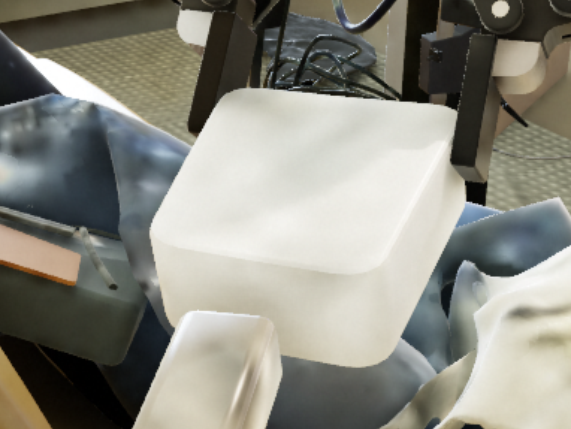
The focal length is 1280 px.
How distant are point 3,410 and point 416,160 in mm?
125

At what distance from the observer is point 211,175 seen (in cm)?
34.3

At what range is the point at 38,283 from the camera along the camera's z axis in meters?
0.554

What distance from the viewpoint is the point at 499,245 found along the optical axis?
60.4 centimetres

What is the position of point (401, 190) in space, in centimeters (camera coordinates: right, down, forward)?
(3.0, -0.6, 32.9)

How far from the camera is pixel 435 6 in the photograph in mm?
1145

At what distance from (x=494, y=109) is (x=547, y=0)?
0.033 meters

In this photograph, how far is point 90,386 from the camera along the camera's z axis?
2.429ft

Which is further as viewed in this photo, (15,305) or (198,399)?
(15,305)

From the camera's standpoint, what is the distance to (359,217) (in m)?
0.322

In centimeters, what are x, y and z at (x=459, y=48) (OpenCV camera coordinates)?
(13.8, -13.2, 101.2)

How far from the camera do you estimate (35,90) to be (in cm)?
69.1

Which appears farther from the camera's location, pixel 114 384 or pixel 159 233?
pixel 114 384

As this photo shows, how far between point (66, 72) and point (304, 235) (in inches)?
50.60

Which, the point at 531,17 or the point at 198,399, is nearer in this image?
the point at 198,399

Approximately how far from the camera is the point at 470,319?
0.591 metres

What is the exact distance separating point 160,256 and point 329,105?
7.1 centimetres
